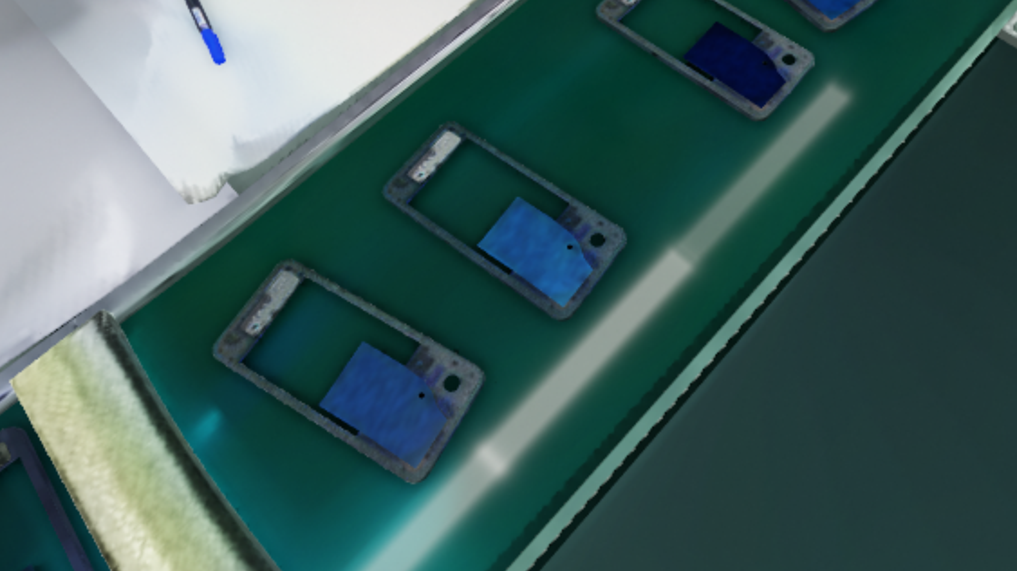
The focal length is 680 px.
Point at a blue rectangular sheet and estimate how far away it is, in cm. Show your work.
Position in the image: (412, 423)
Endpoints: (341, 372), (437, 435)
Size in pixels = √((437 − 341)² + (435 − 372)²) = 115 px
Actual size ≈ 7.4 cm
Depth = focal length × actual size / size in pixels = 680 × 7.4 / 115 = 43.8 cm
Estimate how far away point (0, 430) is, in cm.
41.7
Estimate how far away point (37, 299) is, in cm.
43.8
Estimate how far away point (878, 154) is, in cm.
47.7
